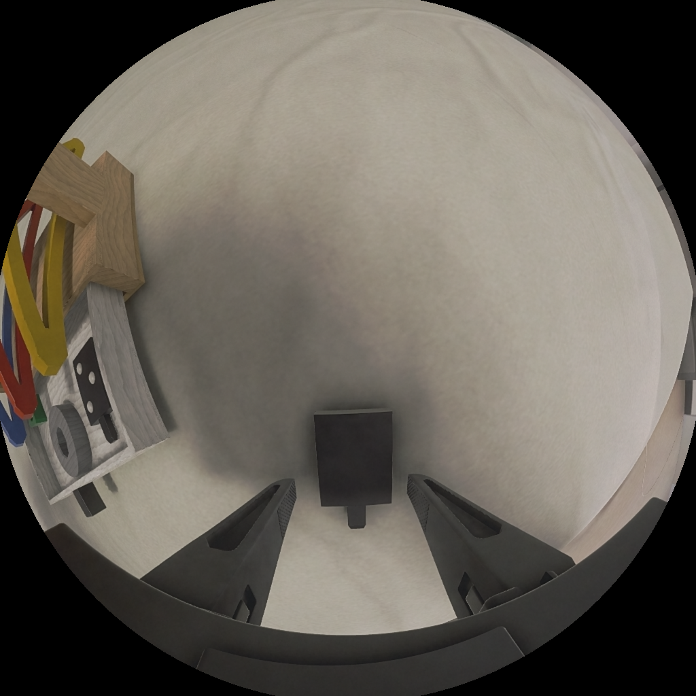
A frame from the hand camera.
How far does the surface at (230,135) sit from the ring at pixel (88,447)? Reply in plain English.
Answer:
The distance from the ring at pixel (88,447) to the surface at (230,135) is 218 mm.
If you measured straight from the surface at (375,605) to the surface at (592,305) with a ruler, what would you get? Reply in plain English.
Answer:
A straight line from the surface at (375,605) to the surface at (592,305) would be 242 mm long.
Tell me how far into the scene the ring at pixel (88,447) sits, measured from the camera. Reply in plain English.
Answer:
Measured from the camera, the ring at pixel (88,447) is 83 mm away.
